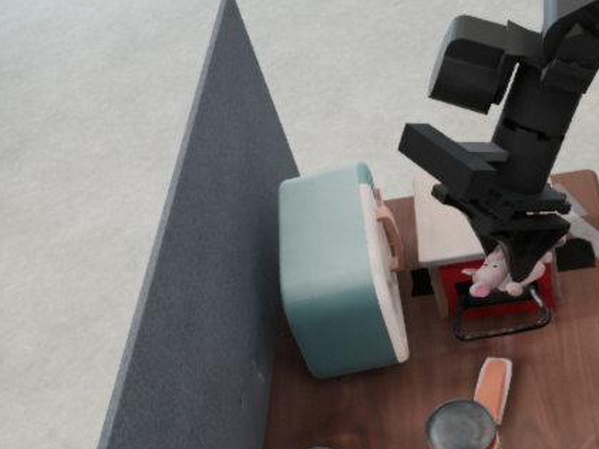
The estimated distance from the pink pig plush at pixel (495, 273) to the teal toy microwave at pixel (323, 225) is 19.7 cm.
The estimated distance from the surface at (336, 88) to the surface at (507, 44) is 191.2 cm.
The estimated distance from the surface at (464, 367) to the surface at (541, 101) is 33.5 cm.
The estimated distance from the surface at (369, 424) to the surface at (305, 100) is 177.9 cm.
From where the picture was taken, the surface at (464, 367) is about 90.8 cm away.
